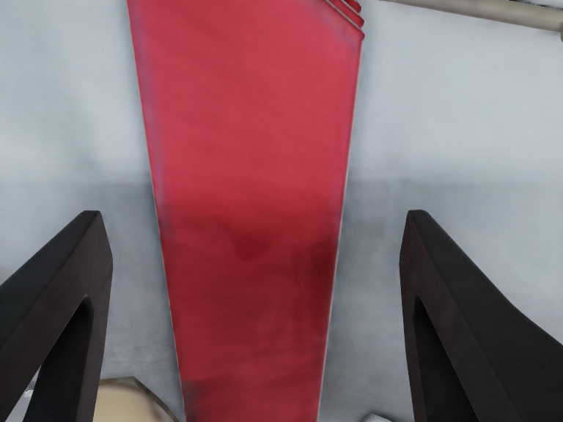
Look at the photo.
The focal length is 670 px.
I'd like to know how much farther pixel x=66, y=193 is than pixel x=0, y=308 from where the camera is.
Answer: 1.8 inches.
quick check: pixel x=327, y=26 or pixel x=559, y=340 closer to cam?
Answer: Pixel x=327, y=26.
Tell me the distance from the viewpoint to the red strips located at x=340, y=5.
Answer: 3.7 inches.
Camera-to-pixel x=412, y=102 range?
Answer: 4.6 inches.
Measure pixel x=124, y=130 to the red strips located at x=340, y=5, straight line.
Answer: 1.9 inches.
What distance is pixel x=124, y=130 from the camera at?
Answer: 4.8 inches.
